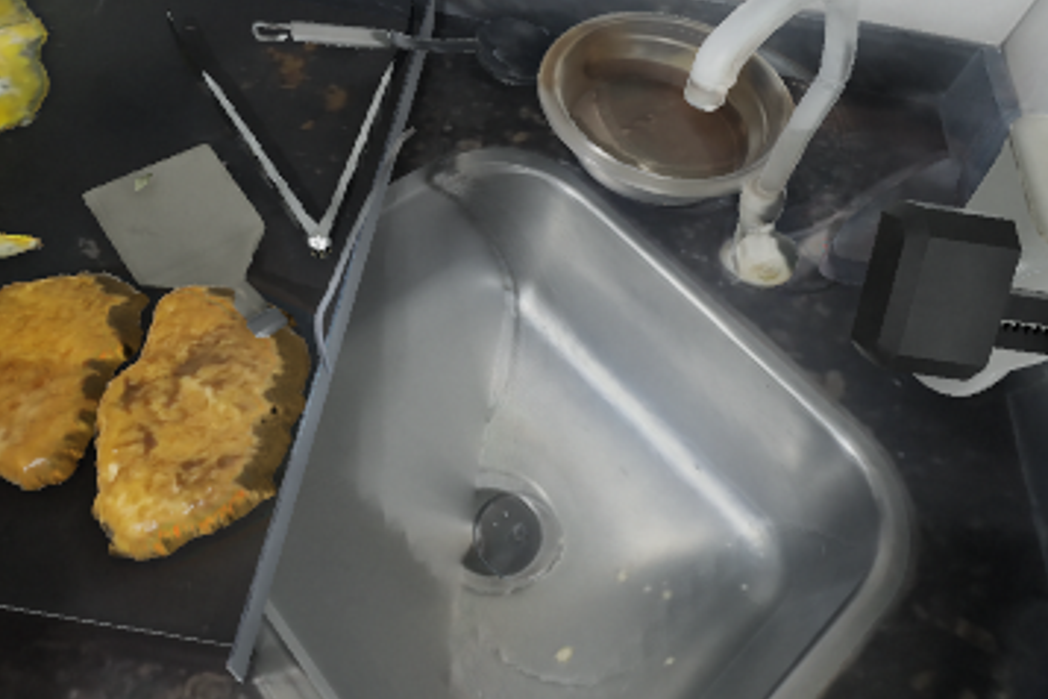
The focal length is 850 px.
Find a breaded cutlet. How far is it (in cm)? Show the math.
Position in the image: (186, 450)
Edges: (150, 557), (235, 308)
Size in the image = √((235 - 150)² + (557 - 308)²) = 263 px
Physical size ≈ 16.8 cm
Distance = focal length · physical size / size in the image = 850 · 16.8 / 263 = 54.3 cm
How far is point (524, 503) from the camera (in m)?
0.787
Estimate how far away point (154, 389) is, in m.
0.551
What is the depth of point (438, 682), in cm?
67.6
